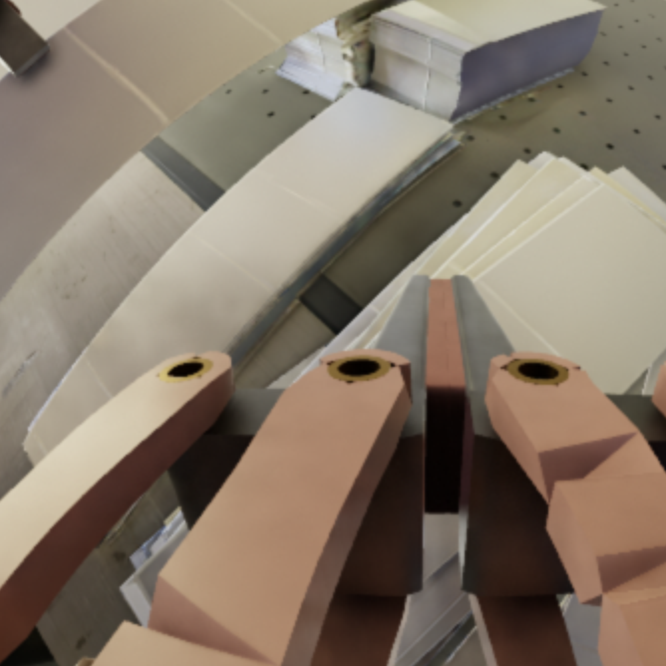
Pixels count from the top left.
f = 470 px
Query: Which lies at a shorter distance from the camera: the grey sheet located at (286,226) or the thin rectangular sheet located at (465,256)? Reply in plain English.
Result: Going with the thin rectangular sheet.
Query: Say how far the thin rectangular sheet located at (465,256) is from the grey sheet located at (286,226). [m] Reply in plain English.
Result: Around 0.119 m, point to point.
Query: camera to the spot at pixel (629,254) distance pls
[m] Reply in plain English.
Result: Estimated at 0.230 m.
Query: Let me know the depth of the spot at pixel (122,60). [m] Reply in plain English.
Result: I'd estimate 0.186 m.
Query: The spot at pixel (585,593) vs the spot at pixel (34,142), which is nearer the lens? Reply in plain English.
Result: I'd say the spot at pixel (585,593).
Query: Out of the spot at pixel (345,88) and the spot at pixel (254,272), which one is the farther away? Reply in plain English.
Result: The spot at pixel (345,88).
Query: Camera distance of the spot at pixel (282,162)? [m] Reply in plain English.
Result: Depth: 0.338 m.
